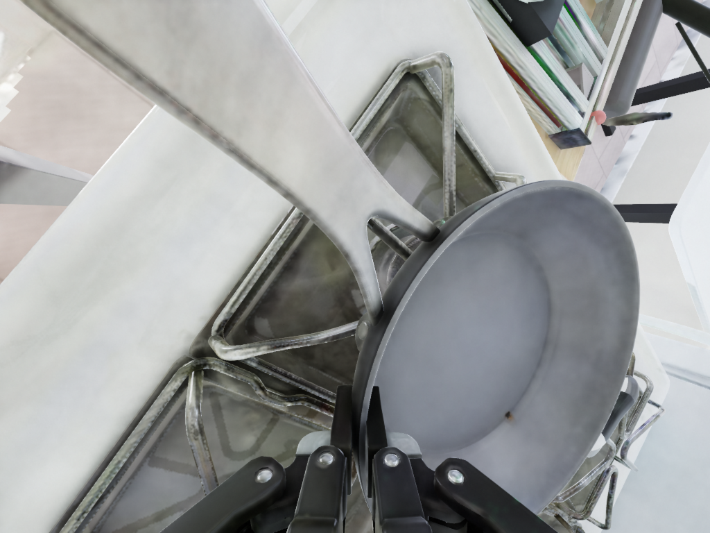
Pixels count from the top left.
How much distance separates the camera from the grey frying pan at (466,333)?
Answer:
It's 18.7 centimeters away.
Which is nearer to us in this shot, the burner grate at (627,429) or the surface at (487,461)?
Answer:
It's the surface at (487,461).
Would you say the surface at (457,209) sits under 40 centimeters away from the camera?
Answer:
yes
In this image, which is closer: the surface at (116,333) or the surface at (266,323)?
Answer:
Looks like the surface at (116,333).
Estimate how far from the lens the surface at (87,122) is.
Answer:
It's 78.2 centimeters away.
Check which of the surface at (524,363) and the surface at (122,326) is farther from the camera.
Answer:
Looks like the surface at (524,363).
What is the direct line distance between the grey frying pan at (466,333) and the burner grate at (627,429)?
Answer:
Just about 37.8 centimeters.
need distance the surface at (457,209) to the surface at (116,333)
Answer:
Close to 24.4 centimeters.
